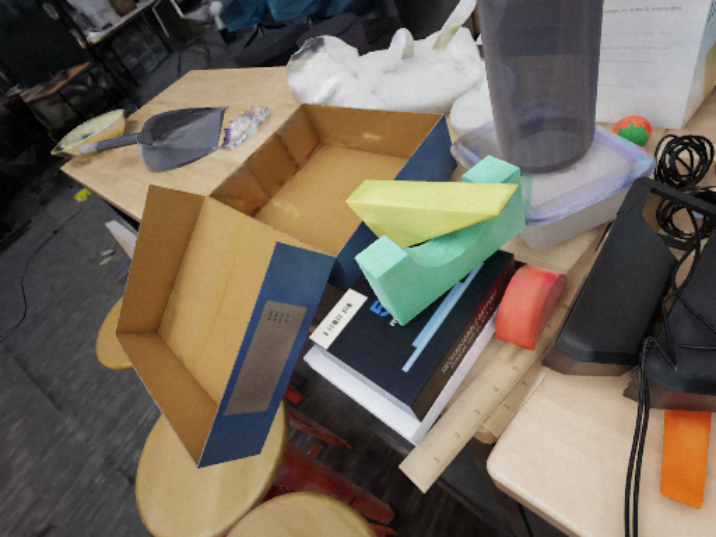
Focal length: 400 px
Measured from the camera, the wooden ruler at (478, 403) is 33.8 cm away.
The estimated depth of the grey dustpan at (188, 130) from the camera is 108.9 cm.
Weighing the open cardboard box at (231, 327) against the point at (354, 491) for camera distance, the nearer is the open cardboard box at (231, 327).
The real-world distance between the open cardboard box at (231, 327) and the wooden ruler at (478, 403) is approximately 31.2 cm.
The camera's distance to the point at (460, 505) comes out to 116.0 cm.
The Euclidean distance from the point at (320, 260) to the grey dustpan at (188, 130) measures 89.3 cm.
